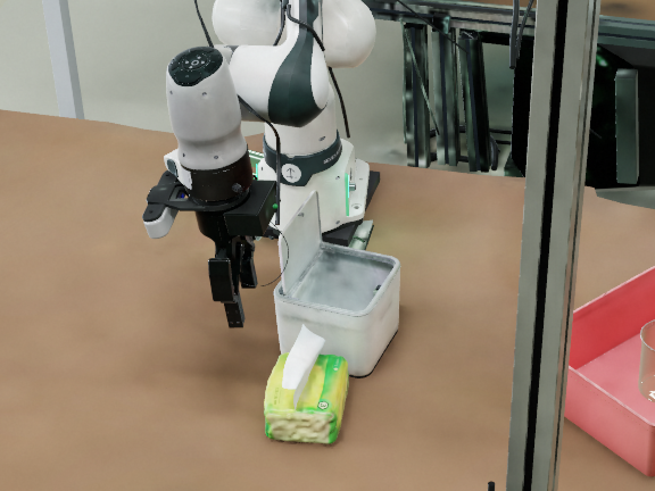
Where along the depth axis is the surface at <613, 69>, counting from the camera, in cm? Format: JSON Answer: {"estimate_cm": 343}
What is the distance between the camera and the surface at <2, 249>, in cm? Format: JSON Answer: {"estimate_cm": 274}
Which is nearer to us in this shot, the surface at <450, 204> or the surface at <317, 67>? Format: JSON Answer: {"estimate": "surface at <317, 67>"}
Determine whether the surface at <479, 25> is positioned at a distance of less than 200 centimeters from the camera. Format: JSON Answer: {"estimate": false}
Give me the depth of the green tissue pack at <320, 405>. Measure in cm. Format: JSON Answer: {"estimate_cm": 231}
